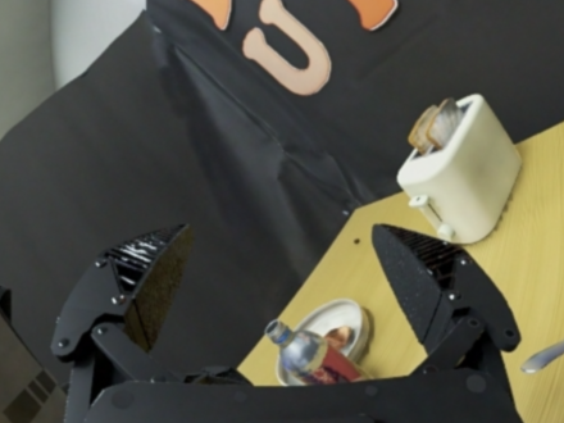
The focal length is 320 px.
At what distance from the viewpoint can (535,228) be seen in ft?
1.219

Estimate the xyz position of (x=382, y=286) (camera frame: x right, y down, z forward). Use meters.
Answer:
(0.201, 0.154, 0.606)

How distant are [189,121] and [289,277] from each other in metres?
0.912

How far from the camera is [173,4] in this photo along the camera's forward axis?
1.039 meters

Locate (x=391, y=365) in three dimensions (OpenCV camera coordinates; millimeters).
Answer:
(165, 236, 423)

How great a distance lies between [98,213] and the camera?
1269mm

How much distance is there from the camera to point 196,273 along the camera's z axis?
142.4cm

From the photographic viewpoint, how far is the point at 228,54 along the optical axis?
1109 millimetres

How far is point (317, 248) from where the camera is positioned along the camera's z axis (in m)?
1.573

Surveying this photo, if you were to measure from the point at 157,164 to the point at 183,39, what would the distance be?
603 mm

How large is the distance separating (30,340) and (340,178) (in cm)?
158.1

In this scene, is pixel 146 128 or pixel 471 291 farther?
pixel 146 128

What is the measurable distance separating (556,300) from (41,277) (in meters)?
1.648

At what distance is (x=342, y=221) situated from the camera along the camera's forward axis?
5.015 ft

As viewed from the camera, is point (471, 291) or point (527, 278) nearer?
point (471, 291)

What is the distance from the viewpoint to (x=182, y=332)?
4.421ft

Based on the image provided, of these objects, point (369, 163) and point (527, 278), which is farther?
point (369, 163)
